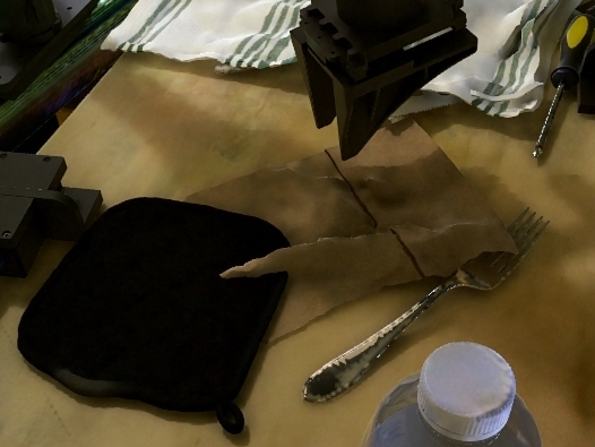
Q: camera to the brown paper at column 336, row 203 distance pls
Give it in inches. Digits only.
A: 22.6
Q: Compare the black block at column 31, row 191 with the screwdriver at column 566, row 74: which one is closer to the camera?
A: black block
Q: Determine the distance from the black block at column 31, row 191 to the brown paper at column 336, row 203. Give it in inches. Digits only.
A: 8.7
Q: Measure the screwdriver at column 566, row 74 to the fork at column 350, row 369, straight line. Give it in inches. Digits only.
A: 13.8
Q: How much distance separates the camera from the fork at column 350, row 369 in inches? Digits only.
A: 18.8
